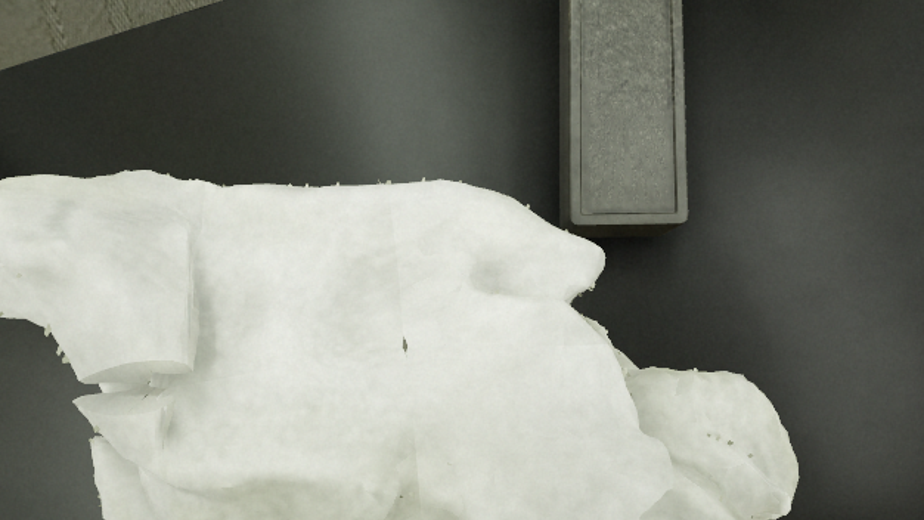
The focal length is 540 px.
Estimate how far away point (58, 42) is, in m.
1.04
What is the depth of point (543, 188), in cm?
26.3
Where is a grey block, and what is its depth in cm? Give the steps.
Location: (638, 59)
Edge pixels: (559, 93), (684, 93)
Span in the image = 684 − 559 = 125 px
True span ≈ 5.4 cm
Distance from the camera = focal length × true span ÷ span in the image = 540 × 5.4 ÷ 125 = 23.3 cm
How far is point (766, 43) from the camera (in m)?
0.27
